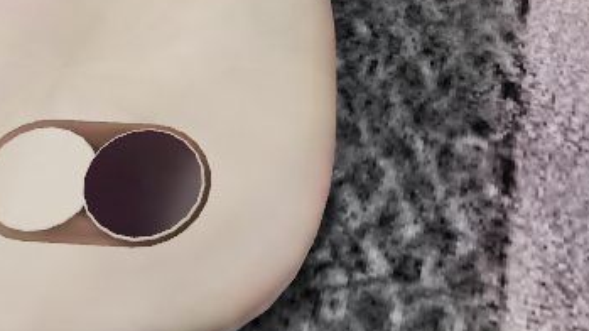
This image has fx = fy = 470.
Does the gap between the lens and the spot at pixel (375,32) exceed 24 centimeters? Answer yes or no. no
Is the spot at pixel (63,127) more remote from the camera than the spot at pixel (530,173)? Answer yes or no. no
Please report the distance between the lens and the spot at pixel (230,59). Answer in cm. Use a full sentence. The estimated depth of the spot at pixel (230,59) from the camera is 9.5 centimeters.
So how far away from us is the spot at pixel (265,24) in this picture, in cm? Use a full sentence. The scene depth at the spot at pixel (265,24) is 9.9 centimeters.
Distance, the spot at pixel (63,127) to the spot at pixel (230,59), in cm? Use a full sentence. The direct distance between the spot at pixel (63,127) and the spot at pixel (230,59) works out to 3.5 centimeters.
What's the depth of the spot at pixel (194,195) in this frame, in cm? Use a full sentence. Measured from the camera, the spot at pixel (194,195) is 8.0 centimeters away.
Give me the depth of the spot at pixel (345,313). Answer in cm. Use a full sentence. The spot at pixel (345,313) has a depth from the camera of 9.3 centimeters.
